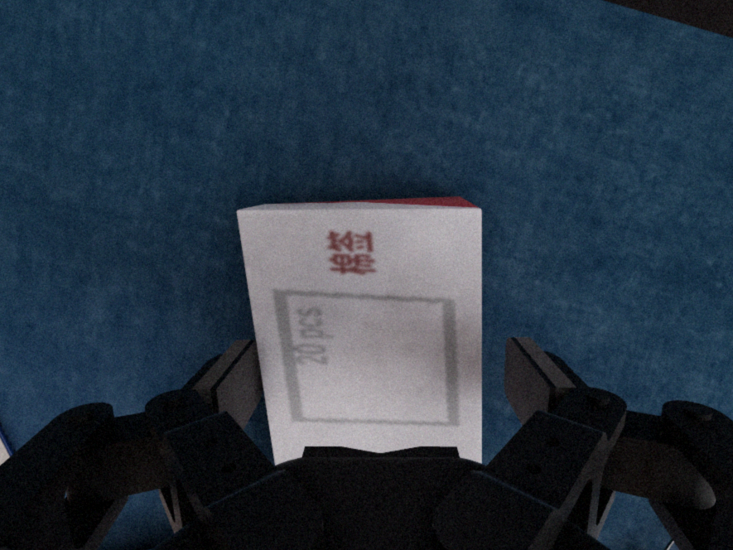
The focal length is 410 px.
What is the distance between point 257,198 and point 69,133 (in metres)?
0.074

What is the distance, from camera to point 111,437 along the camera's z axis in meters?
0.094

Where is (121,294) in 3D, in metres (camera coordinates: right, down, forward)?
(-0.102, 0.008, 0.172)

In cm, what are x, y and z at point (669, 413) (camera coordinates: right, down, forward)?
(6.6, 3.0, 8.9)

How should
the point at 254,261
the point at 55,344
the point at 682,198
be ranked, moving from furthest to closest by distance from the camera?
the point at 55,344, the point at 682,198, the point at 254,261

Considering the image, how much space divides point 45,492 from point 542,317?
160 mm

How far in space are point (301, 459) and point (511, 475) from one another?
1.52 inches

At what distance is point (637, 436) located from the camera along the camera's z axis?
90 mm

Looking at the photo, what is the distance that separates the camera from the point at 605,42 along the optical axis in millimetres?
143

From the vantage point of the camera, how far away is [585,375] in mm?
172

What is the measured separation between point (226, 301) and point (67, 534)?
100 millimetres

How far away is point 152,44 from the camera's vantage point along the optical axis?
0.149 metres

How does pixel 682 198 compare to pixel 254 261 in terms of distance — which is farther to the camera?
pixel 682 198

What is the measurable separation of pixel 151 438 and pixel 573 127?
16.4 cm

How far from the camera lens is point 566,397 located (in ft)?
0.317

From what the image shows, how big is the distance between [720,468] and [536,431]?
0.032 m

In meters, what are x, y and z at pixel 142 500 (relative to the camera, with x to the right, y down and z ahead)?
(-0.107, 0.107, 0.196)

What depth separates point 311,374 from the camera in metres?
0.140

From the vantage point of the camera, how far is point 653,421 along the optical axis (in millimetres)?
95

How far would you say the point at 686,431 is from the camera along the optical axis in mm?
83

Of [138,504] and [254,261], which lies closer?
[254,261]

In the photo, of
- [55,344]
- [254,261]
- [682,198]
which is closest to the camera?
[254,261]

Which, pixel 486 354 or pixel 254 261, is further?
pixel 486 354
